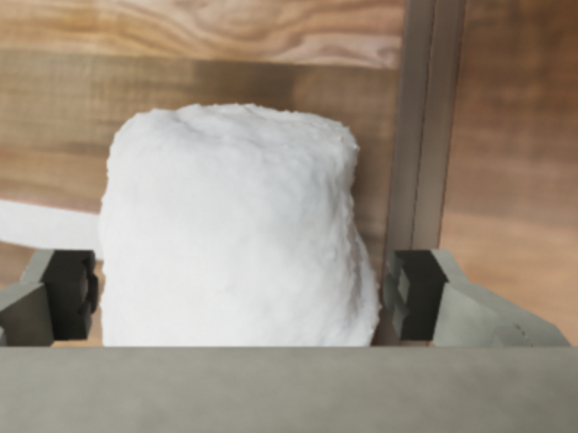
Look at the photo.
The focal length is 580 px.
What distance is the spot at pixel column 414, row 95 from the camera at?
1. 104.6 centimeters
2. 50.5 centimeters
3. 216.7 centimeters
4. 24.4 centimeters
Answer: 4.
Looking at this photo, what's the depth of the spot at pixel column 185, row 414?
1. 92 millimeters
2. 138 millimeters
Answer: 1.
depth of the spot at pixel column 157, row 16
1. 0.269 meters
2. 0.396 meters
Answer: 1.
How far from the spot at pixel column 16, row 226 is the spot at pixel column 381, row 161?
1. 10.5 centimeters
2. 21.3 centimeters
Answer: 2.
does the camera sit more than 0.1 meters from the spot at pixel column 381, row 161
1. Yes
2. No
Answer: 1.
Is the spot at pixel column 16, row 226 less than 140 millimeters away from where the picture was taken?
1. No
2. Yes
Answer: 1.
